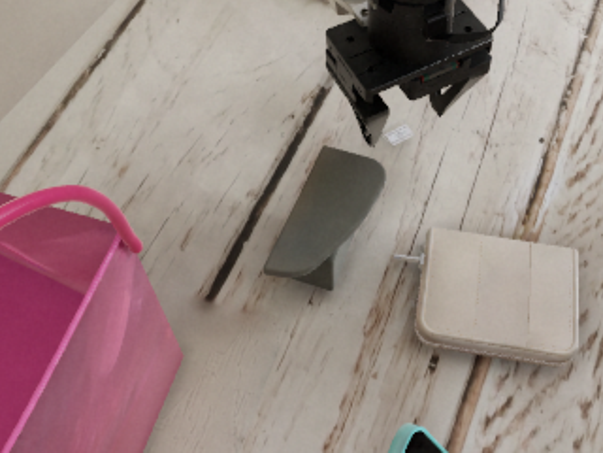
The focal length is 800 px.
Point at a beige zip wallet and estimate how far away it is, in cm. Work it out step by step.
Pixel: (488, 302)
Endpoints: (420, 286), (578, 310)
Apparent span = sqrt((578 - 420)^2 + (310 - 286)^2) = 160 px
Real span: about 11.3 cm
Distance from the camera = focal length * real span / apparent span = 800 * 11.3 / 160 = 56.5 cm
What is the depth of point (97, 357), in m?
0.416
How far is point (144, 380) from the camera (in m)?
0.498
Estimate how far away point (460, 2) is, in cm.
57.0
